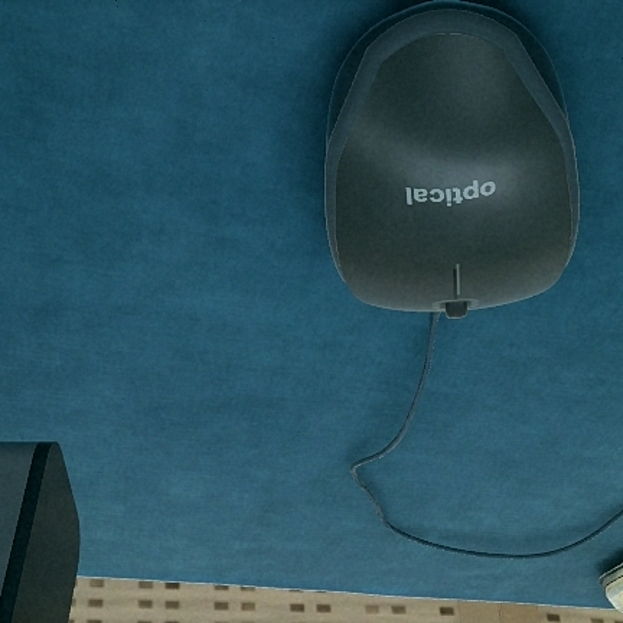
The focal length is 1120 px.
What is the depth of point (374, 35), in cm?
24.6
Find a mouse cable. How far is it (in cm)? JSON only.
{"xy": [400, 436], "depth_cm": 39.4}
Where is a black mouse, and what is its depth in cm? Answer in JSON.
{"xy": [404, 176], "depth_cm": 25.1}
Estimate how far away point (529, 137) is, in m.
0.248
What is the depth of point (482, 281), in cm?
28.1
